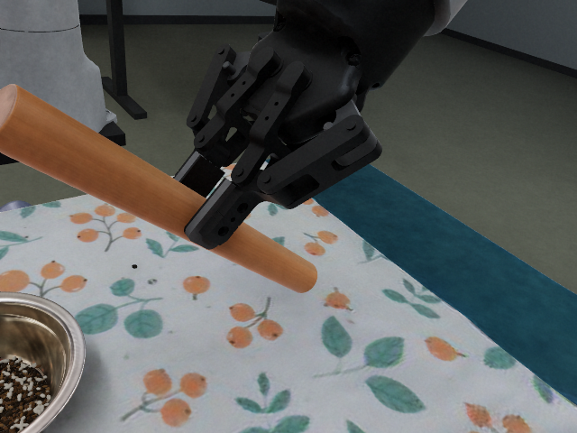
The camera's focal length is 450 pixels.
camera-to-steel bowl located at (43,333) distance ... 0.317 metres
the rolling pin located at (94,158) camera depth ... 0.189 metres
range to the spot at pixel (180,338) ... 0.367 metres
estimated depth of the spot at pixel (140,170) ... 0.209 metres
